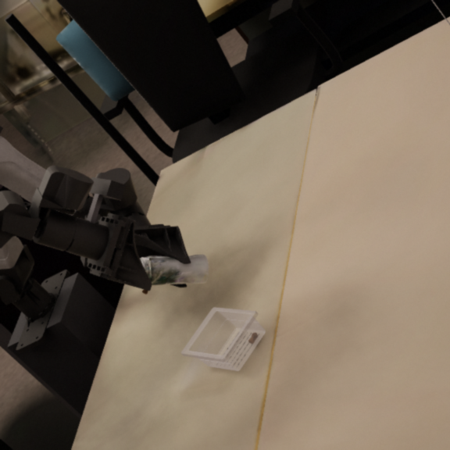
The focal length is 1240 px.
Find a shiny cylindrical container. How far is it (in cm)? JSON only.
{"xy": [197, 270], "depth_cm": 208.5}
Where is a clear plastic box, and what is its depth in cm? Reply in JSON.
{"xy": [227, 344], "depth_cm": 200.8}
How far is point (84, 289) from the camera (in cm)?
243.3
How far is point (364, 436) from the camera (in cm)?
164.8
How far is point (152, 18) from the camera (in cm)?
298.7
